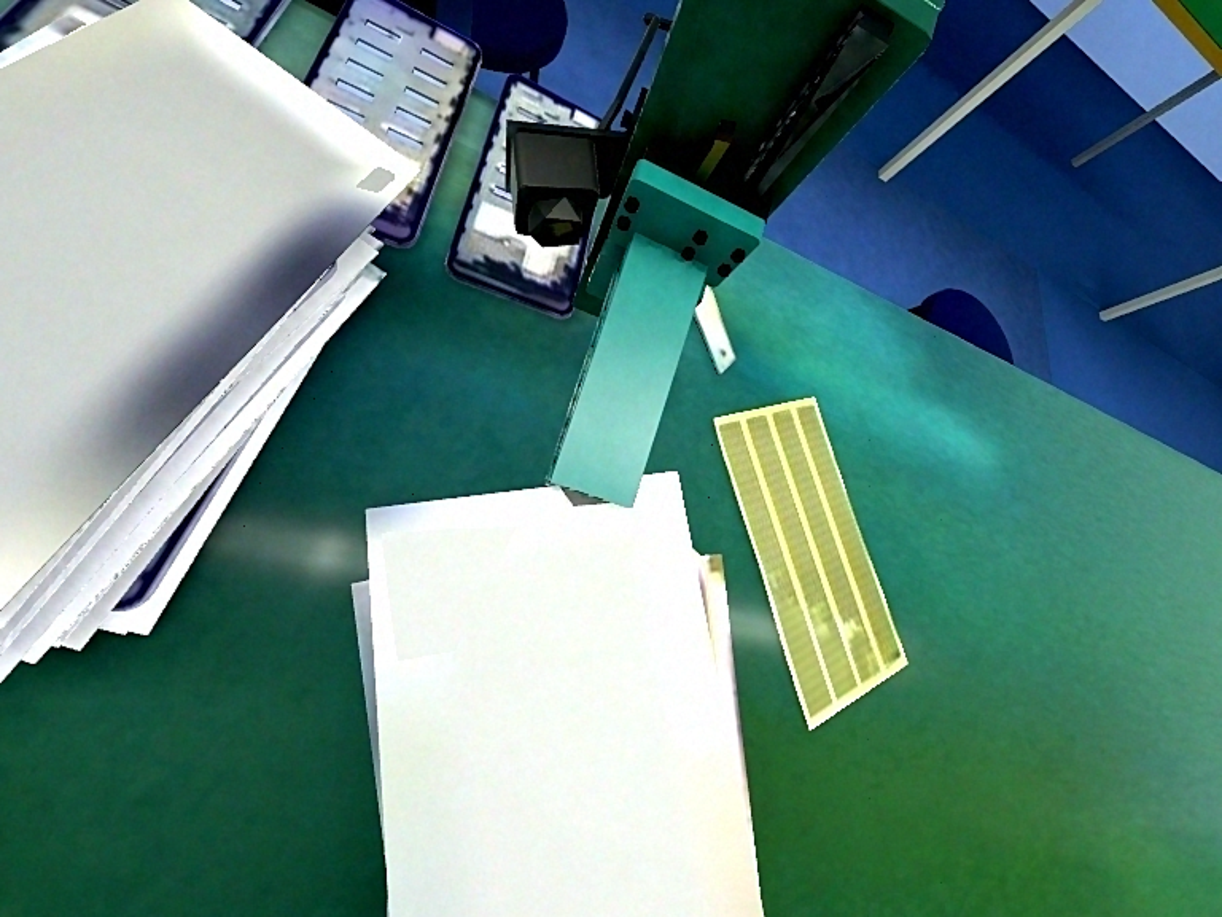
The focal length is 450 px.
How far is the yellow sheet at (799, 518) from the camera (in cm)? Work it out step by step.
Real span ~ 20.1 cm
Edges: (762, 407), (858, 696)
Apparent span = sqrt((858 - 762)**2 + (696 - 407)**2) = 305 px
Depth = focal length * real span / apparent span = 450 * 20.1 / 305 = 29.7 cm
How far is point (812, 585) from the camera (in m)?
0.300
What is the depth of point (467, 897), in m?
0.102
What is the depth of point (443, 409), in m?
0.236
